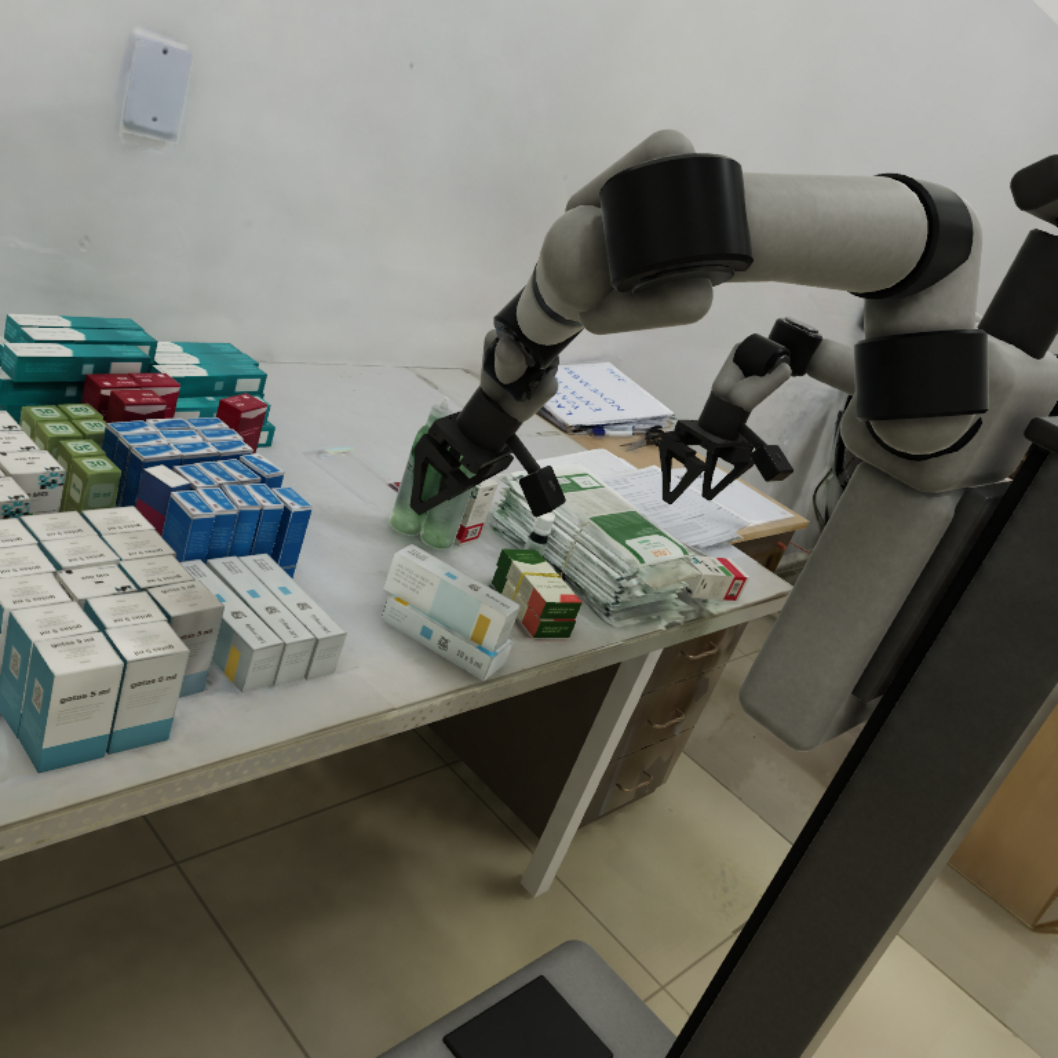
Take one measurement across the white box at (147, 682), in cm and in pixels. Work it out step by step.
True size: about 10.0 cm
Edges: (146, 622), (149, 745)
Size in pixels = sqrt((149 - 146)^2 + (745 - 622)^2) = 123 px
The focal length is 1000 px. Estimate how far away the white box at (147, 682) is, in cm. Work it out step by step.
Depth = focal length * true size / size in pixels = 1000 * 10.0 / 123 = 81.3 cm
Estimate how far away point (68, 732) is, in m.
0.737
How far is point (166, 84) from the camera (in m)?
1.298
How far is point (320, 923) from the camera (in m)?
1.657
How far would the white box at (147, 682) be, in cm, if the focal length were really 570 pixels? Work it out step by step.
Depth = focal length * true size / size in pixels = 570 * 10.0 / 123 = 46.3 cm
